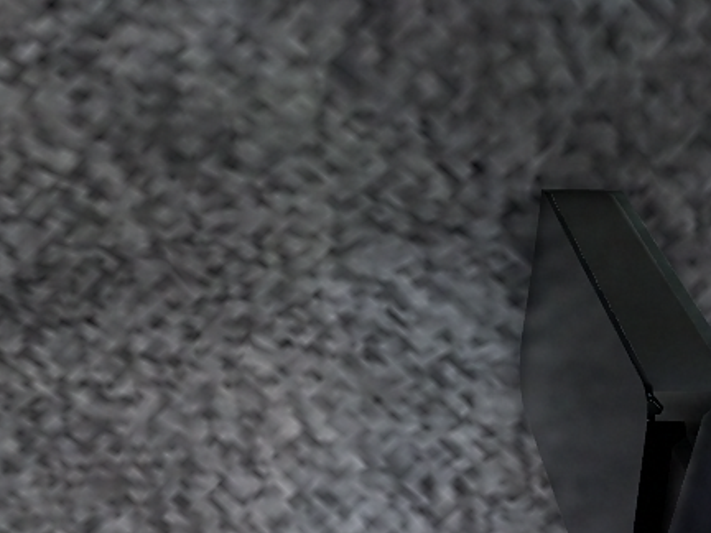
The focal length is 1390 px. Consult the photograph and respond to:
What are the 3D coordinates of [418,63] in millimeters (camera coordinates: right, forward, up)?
(5, 116, 17)

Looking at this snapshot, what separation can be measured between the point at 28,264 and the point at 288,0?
0.04 m

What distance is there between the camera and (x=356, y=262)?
0.423ft

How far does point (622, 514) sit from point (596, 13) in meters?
0.04

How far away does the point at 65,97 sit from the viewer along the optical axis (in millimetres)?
117

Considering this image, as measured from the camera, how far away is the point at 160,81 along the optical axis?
11.7cm

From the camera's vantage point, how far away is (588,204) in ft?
0.39

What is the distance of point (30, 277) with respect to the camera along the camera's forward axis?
0.415 feet

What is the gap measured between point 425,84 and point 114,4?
0.088ft

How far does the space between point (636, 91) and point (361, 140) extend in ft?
0.08

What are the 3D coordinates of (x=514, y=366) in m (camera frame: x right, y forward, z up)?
(0.015, 0.134, -0.009)

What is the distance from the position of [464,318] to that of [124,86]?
3.9cm

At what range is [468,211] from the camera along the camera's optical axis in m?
0.12

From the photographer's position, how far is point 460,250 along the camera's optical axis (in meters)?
0.13

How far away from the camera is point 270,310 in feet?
0.43

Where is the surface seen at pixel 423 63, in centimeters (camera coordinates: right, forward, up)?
(0.6, 11.6, 1.7)

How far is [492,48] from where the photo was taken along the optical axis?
0.12 m

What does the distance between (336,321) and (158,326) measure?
0.02m
